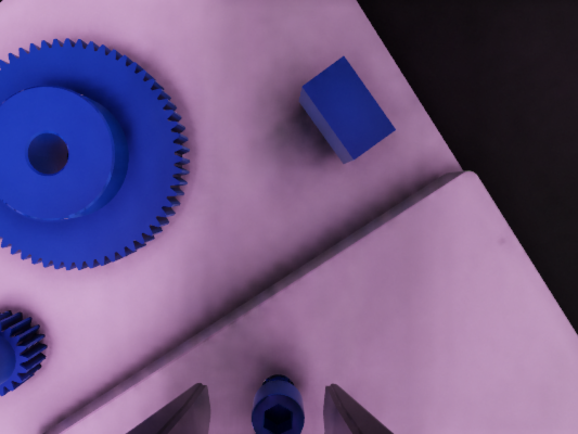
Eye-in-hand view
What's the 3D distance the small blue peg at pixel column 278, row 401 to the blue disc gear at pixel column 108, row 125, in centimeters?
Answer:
About 7.9 centimeters.
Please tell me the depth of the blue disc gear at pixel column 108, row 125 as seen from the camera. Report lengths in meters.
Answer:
Depth: 0.109 meters.
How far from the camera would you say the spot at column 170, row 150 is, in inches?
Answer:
Maybe 4.7 inches.
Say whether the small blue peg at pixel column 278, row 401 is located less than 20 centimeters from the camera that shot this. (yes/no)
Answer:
yes
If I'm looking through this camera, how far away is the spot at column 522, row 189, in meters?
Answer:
Its depth is about 0.139 meters.
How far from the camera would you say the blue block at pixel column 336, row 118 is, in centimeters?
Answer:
About 10.4 centimeters from the camera.
